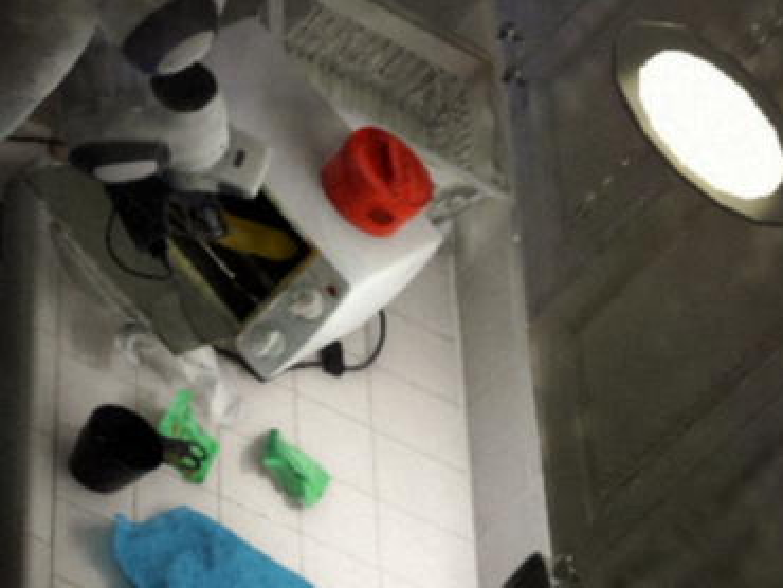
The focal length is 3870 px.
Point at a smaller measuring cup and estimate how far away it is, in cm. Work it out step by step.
Location: (77, 460)
Edge pixels: (70, 448), (120, 490)
Size in the image = sqrt((120 - 70)^2 + (490 - 448)^2) = 65 px
Actual size: about 7.1 cm
Depth = focal length * actual size / size in the image = 3870 * 7.1 / 65 = 422.7 cm
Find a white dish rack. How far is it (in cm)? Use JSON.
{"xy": [405, 24], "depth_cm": 496.6}
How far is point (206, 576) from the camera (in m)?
4.198
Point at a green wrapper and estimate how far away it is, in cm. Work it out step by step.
Location: (284, 462)
Edge pixels: (266, 443), (319, 495)
Size in the image = sqrt((319 - 266)^2 + (495 - 443)^2) = 74 px
Actual size: about 8.7 cm
Depth = focal length * actual size / size in the image = 3870 * 8.7 / 74 = 455.0 cm
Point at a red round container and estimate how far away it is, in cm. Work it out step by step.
Location: (407, 191)
Edge pixels: (339, 146), (412, 218)
Size in the image = sqrt((412 - 339)^2 + (218 - 146)^2) = 103 px
Actual size: about 11.8 cm
Depth = focal length * actual size / size in the image = 3870 * 11.8 / 103 = 443.4 cm
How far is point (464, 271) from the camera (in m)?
4.887
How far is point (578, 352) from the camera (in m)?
3.931
